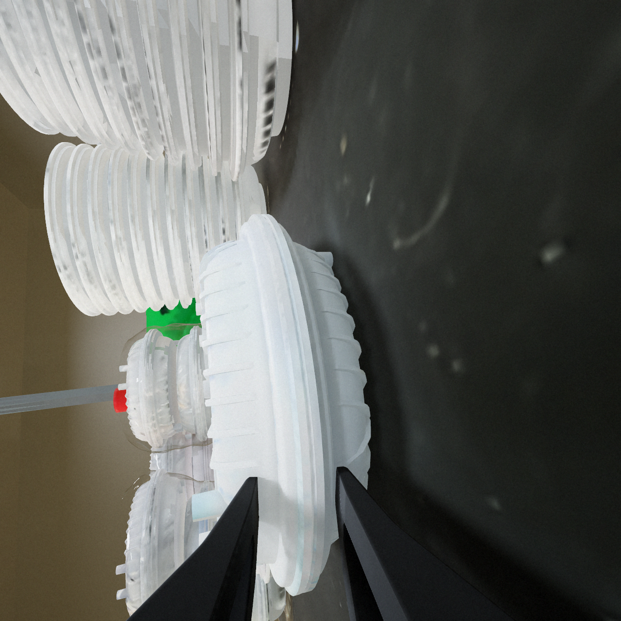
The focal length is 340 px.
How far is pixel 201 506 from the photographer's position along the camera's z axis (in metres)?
0.11

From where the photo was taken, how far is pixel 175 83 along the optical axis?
200 millimetres

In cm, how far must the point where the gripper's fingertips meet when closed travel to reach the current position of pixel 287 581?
3.8

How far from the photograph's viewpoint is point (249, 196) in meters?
0.32

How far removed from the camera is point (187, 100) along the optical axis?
0.635 ft

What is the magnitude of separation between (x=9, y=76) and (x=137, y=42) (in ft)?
0.28

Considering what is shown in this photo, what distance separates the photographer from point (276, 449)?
0.10m

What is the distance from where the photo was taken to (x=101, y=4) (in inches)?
6.99

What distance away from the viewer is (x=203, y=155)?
0.860 feet

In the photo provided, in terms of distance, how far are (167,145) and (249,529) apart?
0.756 feet

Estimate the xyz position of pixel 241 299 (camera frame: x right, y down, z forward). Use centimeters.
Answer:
(-2.3, -0.4, 11.4)

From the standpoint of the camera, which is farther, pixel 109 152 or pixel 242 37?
pixel 109 152

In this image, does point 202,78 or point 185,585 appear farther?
point 202,78

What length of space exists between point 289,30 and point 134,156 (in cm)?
18.0

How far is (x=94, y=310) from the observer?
0.34 metres

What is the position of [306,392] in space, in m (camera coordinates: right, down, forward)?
(-0.001, 0.023, 0.095)

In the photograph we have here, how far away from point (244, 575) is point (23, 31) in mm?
266

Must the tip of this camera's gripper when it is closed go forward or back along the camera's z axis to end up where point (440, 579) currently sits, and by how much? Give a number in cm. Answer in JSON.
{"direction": "back", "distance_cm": 5.1}

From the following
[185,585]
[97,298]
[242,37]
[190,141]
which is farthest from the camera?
[97,298]

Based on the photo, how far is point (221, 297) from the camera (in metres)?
0.12

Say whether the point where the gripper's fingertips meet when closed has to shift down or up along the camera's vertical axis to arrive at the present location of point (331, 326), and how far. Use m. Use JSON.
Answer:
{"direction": "up", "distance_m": 0.050}

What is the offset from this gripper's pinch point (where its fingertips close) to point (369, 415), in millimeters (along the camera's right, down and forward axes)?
(25, -18, 14)

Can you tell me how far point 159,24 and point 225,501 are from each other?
0.754 feet

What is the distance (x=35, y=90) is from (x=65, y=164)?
95 millimetres

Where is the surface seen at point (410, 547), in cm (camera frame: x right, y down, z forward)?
(1.9, 4.4, 6.3)

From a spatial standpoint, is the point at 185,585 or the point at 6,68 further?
the point at 6,68

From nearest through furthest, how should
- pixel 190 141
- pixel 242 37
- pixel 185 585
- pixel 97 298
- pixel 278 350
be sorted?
1. pixel 185 585
2. pixel 278 350
3. pixel 242 37
4. pixel 190 141
5. pixel 97 298
